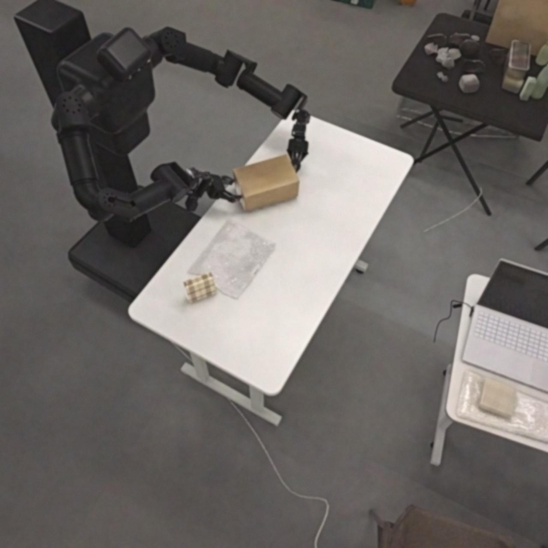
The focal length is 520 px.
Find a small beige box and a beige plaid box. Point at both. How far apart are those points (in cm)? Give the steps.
Small beige box: at (498, 400), depth: about 169.4 cm
Beige plaid box: at (198, 286), depth: about 174.3 cm
Gap across the image: about 105.1 cm
Depth gap = 174.3 - 169.4 = 4.9 cm
Straight-line distance = sqrt(gap across the image^2 + depth gap^2) = sqrt(105.1^2 + 4.9^2) = 105.2 cm
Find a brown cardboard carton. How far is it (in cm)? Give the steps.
Location: (284, 181)
Edge pixels: (236, 191), (296, 173)
Apparent span = sqrt((296 - 236)^2 + (191 - 173)^2) = 63 px
Real span: about 23.9 cm
Distance = focal length * real span / apparent span = 520 * 23.9 / 63 = 197.3 cm
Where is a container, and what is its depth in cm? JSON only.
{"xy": [522, 61], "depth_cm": 245.9}
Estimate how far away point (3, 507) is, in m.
2.196
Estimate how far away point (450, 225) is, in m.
3.000
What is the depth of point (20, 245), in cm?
292.2
